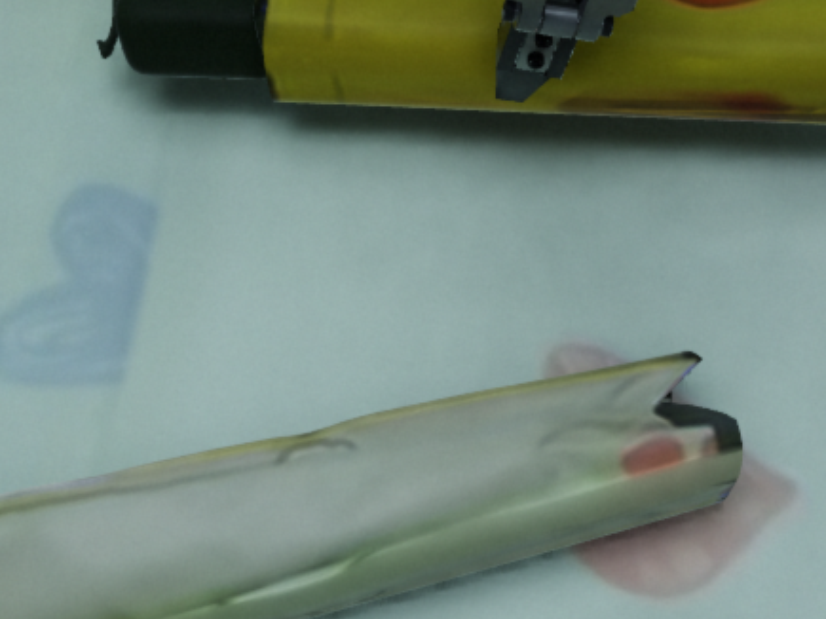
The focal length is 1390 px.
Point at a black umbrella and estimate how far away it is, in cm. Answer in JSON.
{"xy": [196, 0], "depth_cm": 44.2}
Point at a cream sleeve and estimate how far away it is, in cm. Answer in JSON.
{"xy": [97, 551], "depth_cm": 36.4}
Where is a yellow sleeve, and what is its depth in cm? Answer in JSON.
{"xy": [361, 2], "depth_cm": 43.3}
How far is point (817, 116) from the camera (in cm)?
44.6
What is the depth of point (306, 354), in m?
0.446
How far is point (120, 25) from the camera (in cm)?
44.4
